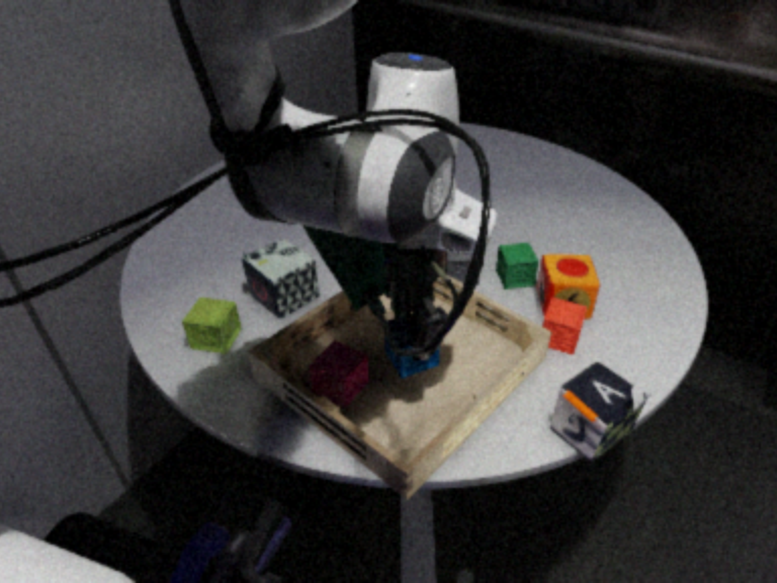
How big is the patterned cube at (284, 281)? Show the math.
Actual size ≈ 10.5 cm
Endpoints: (270, 245), (295, 310)
Size in pixels = √((295 − 270)² + (310 − 245)²) = 70 px
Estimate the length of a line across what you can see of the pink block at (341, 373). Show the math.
Actual size ≈ 8.2 cm
Endpoints: (313, 360), (366, 386)
Size in pixels = √((366 − 313)² + (386 − 360)²) = 59 px
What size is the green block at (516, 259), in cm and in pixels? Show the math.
Actual size ≈ 7.4 cm
Endpoints: (516, 242), (516, 286)
Size in pixels = 286 − 242 = 44 px
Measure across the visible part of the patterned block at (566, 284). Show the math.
Actual size ≈ 9.2 cm
Endpoints: (538, 282), (598, 288)
Size in pixels = √((598 − 538)² + (288 − 282)²) = 60 px
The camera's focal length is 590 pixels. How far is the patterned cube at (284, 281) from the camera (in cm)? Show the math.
Distance from the camera = focal length × actual size ÷ size in pixels = 590 × 10.5 ÷ 70 = 88.5 cm
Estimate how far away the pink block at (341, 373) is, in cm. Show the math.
Distance from the camera = focal length × actual size ÷ size in pixels = 590 × 8.2 ÷ 59 = 82.0 cm
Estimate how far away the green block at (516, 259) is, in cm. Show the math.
Distance from the camera = focal length × actual size ÷ size in pixels = 590 × 7.4 ÷ 44 = 99.2 cm
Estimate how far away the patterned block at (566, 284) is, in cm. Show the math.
Distance from the camera = focal length × actual size ÷ size in pixels = 590 × 9.2 ÷ 60 = 90.5 cm
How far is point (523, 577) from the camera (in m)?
1.35
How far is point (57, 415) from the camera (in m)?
1.20
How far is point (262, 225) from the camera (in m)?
1.08
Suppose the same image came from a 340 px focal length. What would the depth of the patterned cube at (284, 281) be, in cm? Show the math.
Distance from the camera = focal length × actual size ÷ size in pixels = 340 × 10.5 ÷ 70 = 51.0 cm
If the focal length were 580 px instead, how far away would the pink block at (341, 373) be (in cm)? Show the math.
Distance from the camera = focal length × actual size ÷ size in pixels = 580 × 8.2 ÷ 59 = 80.6 cm
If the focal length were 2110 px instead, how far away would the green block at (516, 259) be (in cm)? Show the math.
Distance from the camera = focal length × actual size ÷ size in pixels = 2110 × 7.4 ÷ 44 = 354.9 cm
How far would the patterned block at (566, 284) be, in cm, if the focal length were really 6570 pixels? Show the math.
Distance from the camera = focal length × actual size ÷ size in pixels = 6570 × 9.2 ÷ 60 = 1007.4 cm
